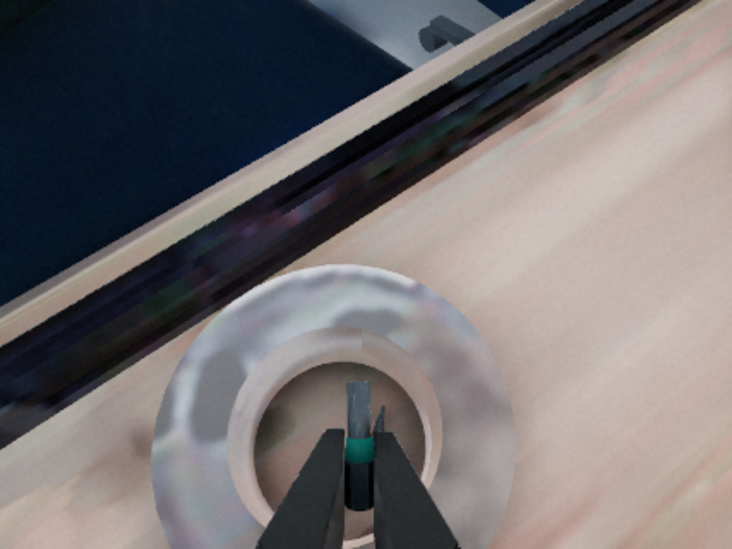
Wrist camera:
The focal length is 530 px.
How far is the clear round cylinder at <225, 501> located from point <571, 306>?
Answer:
13.5 cm
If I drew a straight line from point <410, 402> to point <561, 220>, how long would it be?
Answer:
9.4 cm
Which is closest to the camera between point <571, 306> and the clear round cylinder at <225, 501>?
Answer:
the clear round cylinder at <225, 501>
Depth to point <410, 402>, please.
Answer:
18.2 cm
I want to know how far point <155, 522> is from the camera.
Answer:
16.6 cm
